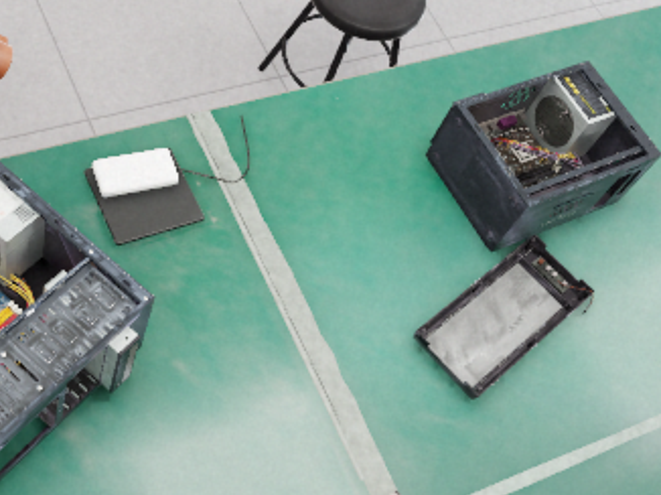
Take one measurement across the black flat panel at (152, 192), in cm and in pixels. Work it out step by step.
Real size ≈ 17.1 cm
Edges: (99, 208), (187, 182)
Size in pixels = sqrt((187 - 99)^2 + (208 - 182)^2) = 92 px
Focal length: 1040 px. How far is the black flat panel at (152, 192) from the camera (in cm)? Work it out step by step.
Distance = focal length * real size / size in pixels = 1040 * 17.1 / 92 = 193.3 cm
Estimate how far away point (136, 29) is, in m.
3.089
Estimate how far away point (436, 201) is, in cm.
200.3
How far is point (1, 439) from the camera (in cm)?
142.9
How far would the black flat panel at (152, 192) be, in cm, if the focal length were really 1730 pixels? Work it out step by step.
Distance = focal length * real size / size in pixels = 1730 * 17.1 / 92 = 321.6 cm
